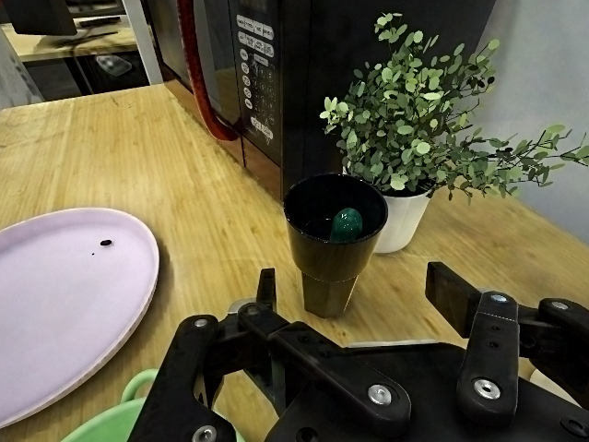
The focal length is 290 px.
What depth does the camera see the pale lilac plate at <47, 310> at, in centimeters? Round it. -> Approximately 29cm.
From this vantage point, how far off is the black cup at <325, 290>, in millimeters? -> Depth: 242mm.
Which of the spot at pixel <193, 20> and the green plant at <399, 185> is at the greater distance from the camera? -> The spot at pixel <193, 20>, by depth.
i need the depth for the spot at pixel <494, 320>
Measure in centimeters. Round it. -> I'd estimate 9cm.
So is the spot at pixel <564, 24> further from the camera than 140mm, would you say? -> Yes.
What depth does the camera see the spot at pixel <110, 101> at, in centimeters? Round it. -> I'd say 67cm.
